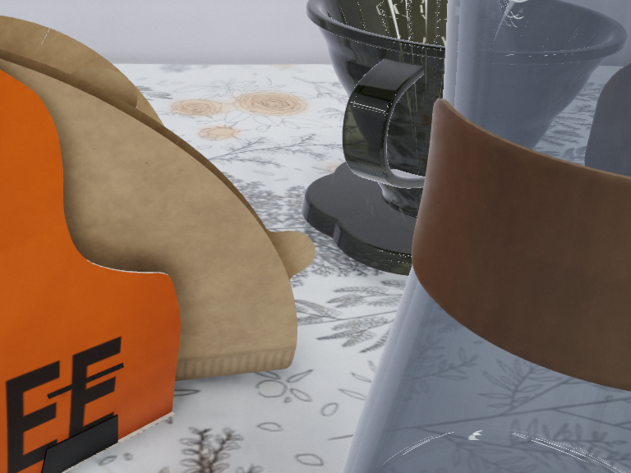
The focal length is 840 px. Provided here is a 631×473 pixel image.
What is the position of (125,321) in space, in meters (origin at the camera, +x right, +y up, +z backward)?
(-0.043, -0.019, -0.187)

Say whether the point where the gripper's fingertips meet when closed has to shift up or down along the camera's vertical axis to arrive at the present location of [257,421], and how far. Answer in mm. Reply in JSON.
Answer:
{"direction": "down", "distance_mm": 38}

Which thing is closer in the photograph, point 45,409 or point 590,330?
point 590,330

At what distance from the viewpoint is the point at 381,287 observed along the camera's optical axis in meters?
0.29

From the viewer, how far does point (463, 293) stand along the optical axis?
131mm

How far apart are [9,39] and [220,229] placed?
60 mm

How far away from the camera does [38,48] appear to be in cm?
18.0

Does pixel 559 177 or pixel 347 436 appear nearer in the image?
pixel 559 177

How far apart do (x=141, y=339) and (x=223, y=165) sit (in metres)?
0.19

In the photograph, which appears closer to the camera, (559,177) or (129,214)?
(559,177)

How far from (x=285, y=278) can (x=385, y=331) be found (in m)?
0.07

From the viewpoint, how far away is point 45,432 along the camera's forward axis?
18.7cm

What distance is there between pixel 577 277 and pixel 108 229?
0.10 metres

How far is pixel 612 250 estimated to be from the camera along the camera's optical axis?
0.11m

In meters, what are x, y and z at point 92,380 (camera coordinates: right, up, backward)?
(-0.050, -0.033, -0.188)

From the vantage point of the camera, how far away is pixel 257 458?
0.685 feet

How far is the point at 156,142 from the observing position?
0.17 m

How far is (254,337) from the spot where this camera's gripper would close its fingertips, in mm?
140

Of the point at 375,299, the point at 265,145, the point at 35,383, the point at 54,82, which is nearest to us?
the point at 54,82

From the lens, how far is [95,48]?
0.48m

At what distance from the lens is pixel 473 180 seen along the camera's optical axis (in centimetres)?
12.5

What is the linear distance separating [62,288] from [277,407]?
0.257 feet

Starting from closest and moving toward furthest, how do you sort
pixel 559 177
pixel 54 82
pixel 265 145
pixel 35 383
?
pixel 559 177, pixel 54 82, pixel 35 383, pixel 265 145

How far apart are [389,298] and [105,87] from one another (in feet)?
0.48

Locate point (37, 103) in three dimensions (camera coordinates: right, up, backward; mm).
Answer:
(-51, 24, -152)

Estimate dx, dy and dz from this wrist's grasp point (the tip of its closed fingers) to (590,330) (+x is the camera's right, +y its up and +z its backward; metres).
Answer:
(0.038, -0.003, -0.031)

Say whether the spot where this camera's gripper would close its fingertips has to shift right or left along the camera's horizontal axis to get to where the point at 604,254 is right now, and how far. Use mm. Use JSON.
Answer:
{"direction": "right", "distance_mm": 38}
